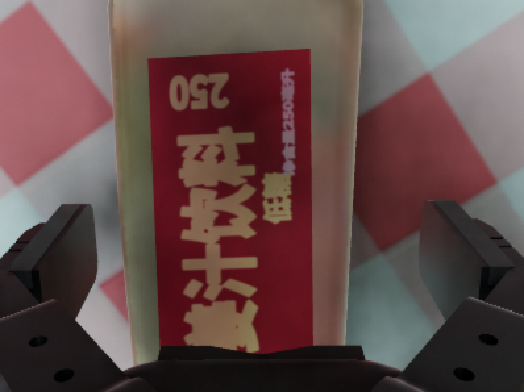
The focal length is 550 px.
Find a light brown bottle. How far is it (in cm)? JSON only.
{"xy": [249, 107], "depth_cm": 12.3}
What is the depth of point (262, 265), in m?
0.13
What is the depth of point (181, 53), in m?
0.12
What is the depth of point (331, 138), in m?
0.12
